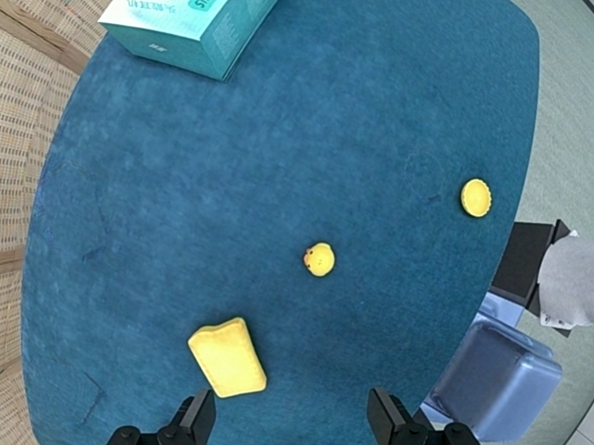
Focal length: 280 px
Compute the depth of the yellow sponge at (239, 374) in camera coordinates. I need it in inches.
11.9 inches
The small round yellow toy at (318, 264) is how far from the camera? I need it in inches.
11.7 inches
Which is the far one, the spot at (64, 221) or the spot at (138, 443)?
The spot at (64, 221)
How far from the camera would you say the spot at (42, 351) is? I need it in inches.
12.4 inches
